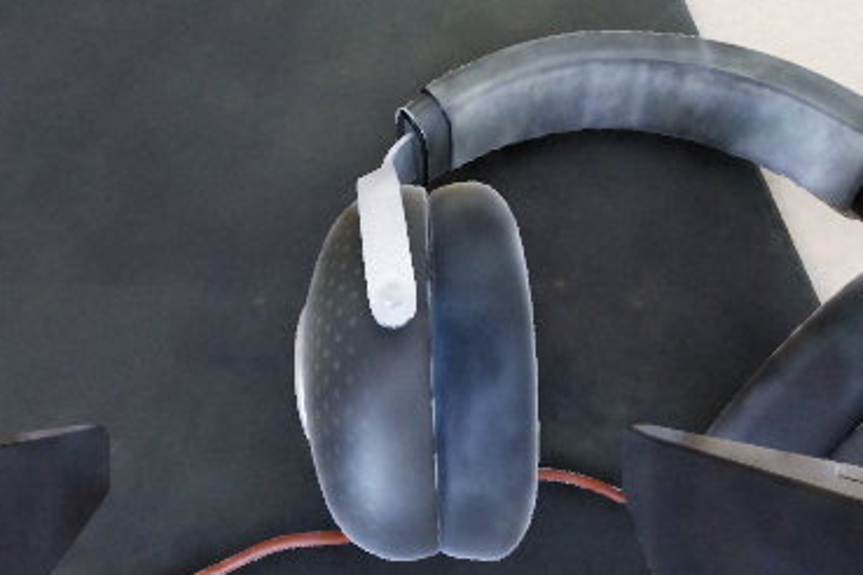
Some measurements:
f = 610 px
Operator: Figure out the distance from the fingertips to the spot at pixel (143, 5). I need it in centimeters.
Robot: 29.7 cm.
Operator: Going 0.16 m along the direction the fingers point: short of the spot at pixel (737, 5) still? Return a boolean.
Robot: True
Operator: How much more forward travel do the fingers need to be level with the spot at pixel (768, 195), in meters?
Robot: 0.168 m.
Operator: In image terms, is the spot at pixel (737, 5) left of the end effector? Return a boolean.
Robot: False
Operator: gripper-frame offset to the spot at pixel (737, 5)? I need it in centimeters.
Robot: Right: 15.9 cm, up: 15.2 cm, forward: 22.0 cm.
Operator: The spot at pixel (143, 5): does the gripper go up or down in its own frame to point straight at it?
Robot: Up.
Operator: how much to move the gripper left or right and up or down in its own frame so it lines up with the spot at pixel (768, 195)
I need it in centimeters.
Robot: Right: 14.8 cm, up: 5.2 cm.
